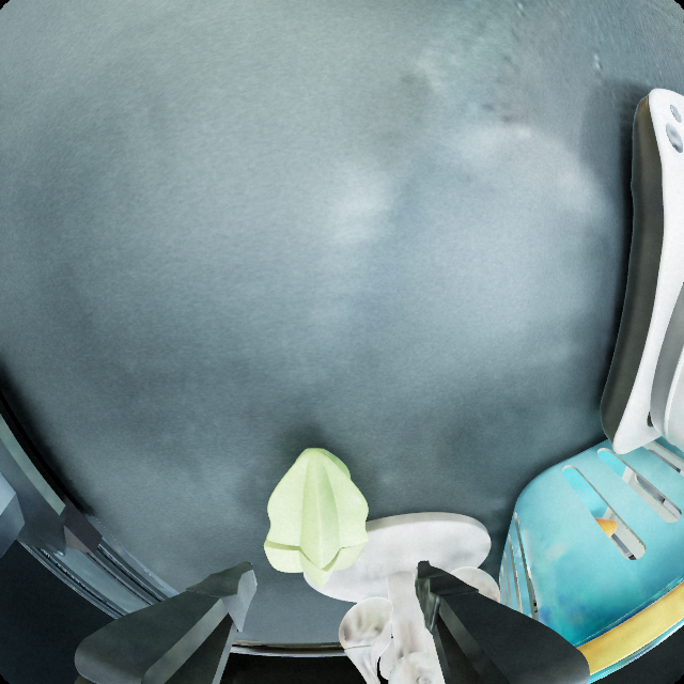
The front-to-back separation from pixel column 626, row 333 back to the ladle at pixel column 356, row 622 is 2.8 centimetres.
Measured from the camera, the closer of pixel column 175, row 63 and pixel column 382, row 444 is pixel column 175, row 63.
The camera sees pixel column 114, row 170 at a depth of 9.3 centimetres.
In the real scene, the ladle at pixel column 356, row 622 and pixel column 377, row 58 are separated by 25.9 centimetres, point to point.
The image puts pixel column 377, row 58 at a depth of 8.2 centimetres.
